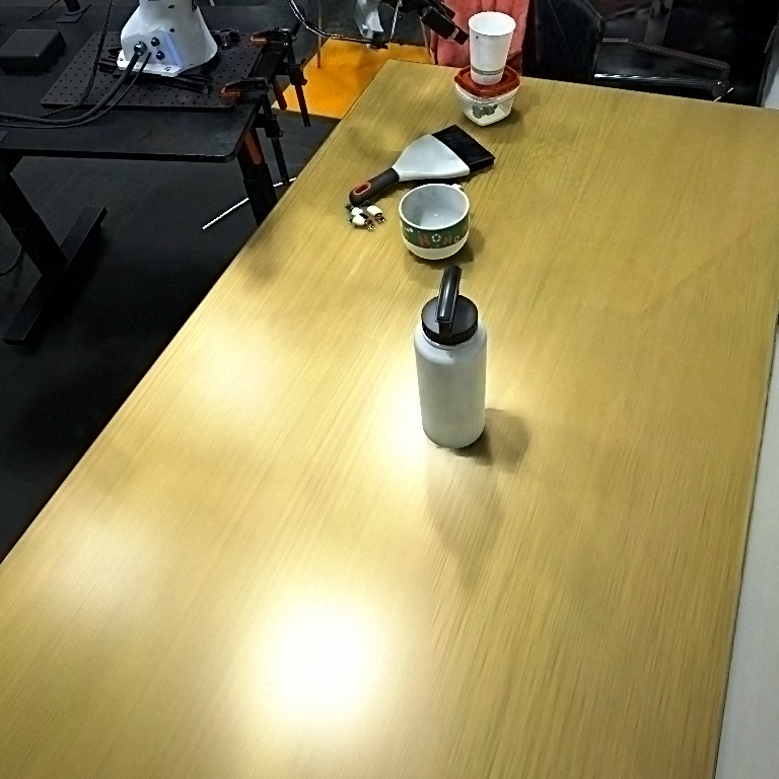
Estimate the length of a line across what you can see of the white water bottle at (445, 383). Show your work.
Real size ≈ 8.8 cm
Opposite edges: (417, 384), (485, 382)
Apparent size = √((485 - 417)² + (384 - 382)²) = 68 px
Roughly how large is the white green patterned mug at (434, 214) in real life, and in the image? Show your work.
Real size ≈ 13.5 cm
Opposite edges: (434, 183), (434, 259)
Apparent size = 259 - 183 = 76 px
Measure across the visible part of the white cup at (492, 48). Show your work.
Real size ≈ 7.5 cm
Opposite edges: (469, 48), (508, 48)
Apparent size = 508 - 469 = 39 px
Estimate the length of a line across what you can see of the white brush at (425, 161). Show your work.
Real size ≈ 27.1 cm
Opposite edges: (353, 188), (478, 143)
Apparent size = √((478 - 353)² + (188 - 143)²) = 133 px
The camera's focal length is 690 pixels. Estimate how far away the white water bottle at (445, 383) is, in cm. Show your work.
Distance from the camera = focal length × real size / apparent size = 690 × 8.8 / 68 = 89.3 cm
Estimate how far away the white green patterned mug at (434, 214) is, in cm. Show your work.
Distance from the camera = focal length × real size / apparent size = 690 × 13.5 / 76 = 122.6 cm
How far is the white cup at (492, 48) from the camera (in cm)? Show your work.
Distance from the camera = focal length × real size / apparent size = 690 × 7.5 / 39 = 132.7 cm
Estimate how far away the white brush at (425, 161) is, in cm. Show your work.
Distance from the camera = focal length × real size / apparent size = 690 × 27.1 / 133 = 140.6 cm
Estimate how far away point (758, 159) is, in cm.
129.4
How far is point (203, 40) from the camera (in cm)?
149.4
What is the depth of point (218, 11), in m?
1.727
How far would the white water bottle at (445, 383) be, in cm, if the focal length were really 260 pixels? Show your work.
Distance from the camera = focal length × real size / apparent size = 260 × 8.8 / 68 = 33.6 cm
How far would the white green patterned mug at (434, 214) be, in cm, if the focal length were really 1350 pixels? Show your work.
Distance from the camera = focal length × real size / apparent size = 1350 × 13.5 / 76 = 239.8 cm
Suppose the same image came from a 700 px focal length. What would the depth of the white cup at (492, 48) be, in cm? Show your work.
Distance from the camera = focal length × real size / apparent size = 700 × 7.5 / 39 = 134.6 cm
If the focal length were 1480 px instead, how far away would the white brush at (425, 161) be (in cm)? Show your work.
Distance from the camera = focal length × real size / apparent size = 1480 × 27.1 / 133 = 301.6 cm
